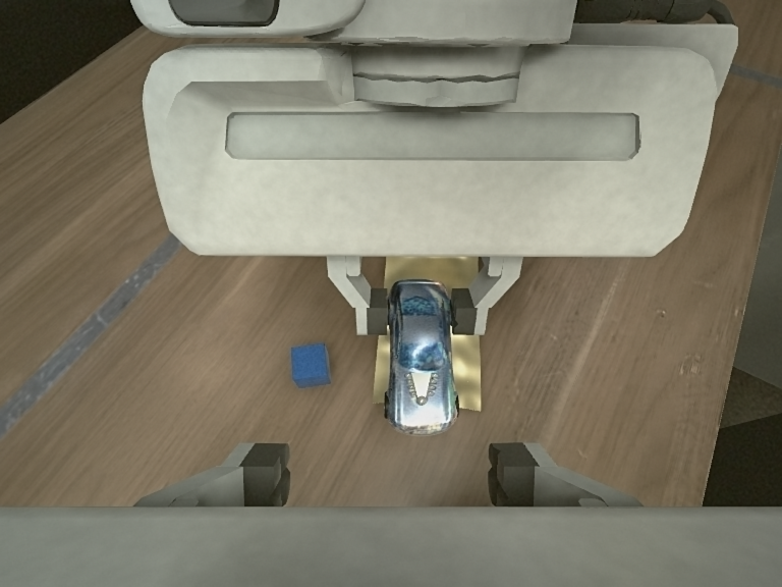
Q: What's the minimum gripper opening that fits around the blue block at [315, 374]?
A: 2.6 centimetres
Q: Width of the toy car at [411, 334] please.
A: 2.9 centimetres
Q: If you measured the toy car at [411, 334] with a tape, what would you get along its longest side?
A: 7.5 centimetres
Q: Need depth of the toy car at [411, 334] from the camera.
A: 19.5 centimetres
Q: Find the depth of the blue block at [315, 374].
A: 30.6 centimetres
